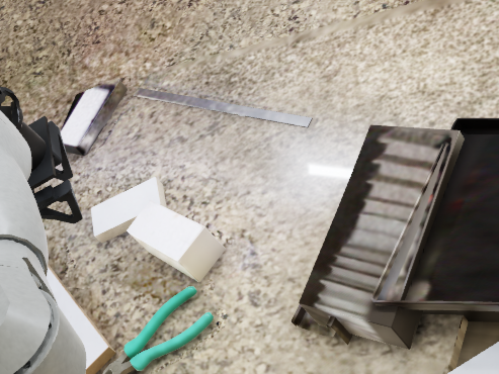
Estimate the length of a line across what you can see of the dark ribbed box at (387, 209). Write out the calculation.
Real size ≈ 23.8 cm
Edges: (353, 334), (410, 127)
Size in the image = √((410 - 353)² + (334 - 127)²) = 215 px
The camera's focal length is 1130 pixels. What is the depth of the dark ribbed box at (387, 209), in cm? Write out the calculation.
Distance from the camera = focal length · real size / size in the image = 1130 · 23.8 / 215 = 125.1 cm
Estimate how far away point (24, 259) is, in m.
1.00
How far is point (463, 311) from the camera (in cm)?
117.4
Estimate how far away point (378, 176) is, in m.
1.25
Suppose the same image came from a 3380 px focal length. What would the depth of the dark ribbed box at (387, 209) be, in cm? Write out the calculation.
Distance from the camera = focal length · real size / size in the image = 3380 · 23.8 / 215 = 374.2 cm
